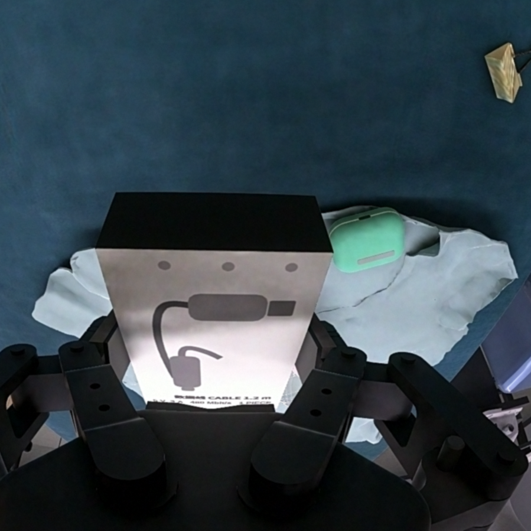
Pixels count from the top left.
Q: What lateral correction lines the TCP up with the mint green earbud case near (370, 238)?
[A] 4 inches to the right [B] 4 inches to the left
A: A
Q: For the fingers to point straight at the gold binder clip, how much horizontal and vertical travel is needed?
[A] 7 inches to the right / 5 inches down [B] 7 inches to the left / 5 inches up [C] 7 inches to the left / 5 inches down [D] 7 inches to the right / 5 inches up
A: D
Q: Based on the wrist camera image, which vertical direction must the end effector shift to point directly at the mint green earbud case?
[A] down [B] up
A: B
